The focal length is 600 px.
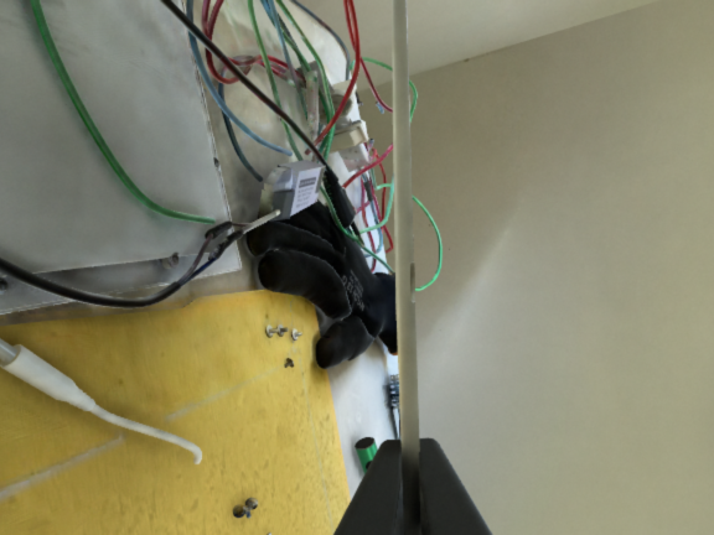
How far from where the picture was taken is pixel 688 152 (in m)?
1.005

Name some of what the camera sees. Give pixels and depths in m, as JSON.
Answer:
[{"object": "panel cover", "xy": [403, 211], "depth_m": 0.111}, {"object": "white led driver box", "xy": [304, 180], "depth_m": 0.388}, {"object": "black cable", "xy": [77, 295], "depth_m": 0.233}]

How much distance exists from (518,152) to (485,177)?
0.076m

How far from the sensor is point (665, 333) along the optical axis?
1027mm

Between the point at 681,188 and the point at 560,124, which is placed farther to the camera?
the point at 560,124

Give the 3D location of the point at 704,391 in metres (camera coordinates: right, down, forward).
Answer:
(0.599, 0.214, 1.007)

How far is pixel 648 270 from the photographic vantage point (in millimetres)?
1034

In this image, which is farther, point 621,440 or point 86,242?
point 621,440

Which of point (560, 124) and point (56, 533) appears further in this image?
point (560, 124)

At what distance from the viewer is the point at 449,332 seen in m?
1.172

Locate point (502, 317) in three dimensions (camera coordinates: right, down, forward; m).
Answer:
(0.278, 0.096, 1.132)

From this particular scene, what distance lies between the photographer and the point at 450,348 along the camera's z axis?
117.2cm

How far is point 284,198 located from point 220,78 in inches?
3.11

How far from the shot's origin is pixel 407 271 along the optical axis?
0.106 m

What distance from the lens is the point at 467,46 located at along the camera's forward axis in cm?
107.6

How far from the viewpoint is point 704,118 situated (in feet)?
3.263

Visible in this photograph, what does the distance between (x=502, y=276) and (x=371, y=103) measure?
0.439 metres

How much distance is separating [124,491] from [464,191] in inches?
38.64
